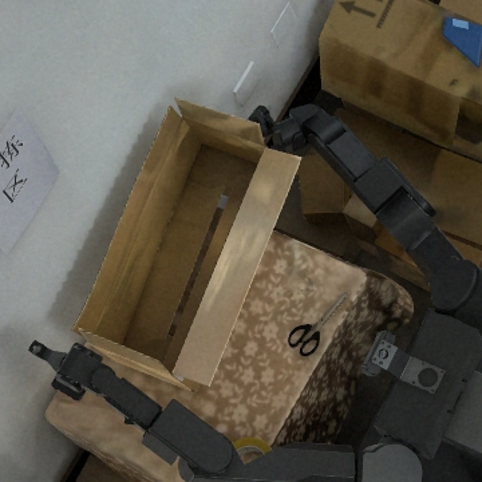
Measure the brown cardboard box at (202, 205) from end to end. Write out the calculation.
Physical size ≈ 57.3 cm
Opposite edges: (136, 369), (239, 117)
Size in the image = √((239 − 136)² + (369 − 117)²) = 272 px
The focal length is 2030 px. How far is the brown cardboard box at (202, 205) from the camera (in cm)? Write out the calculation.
Depth = focal length × physical size ÷ size in the image = 2030 × 57.3 ÷ 272 = 427.6 cm
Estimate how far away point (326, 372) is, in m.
4.433
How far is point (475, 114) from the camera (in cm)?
471.3
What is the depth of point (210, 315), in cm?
424.1
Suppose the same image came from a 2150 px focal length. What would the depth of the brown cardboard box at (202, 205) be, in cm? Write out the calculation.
Depth = focal length × physical size ÷ size in the image = 2150 × 57.3 ÷ 272 = 452.9 cm
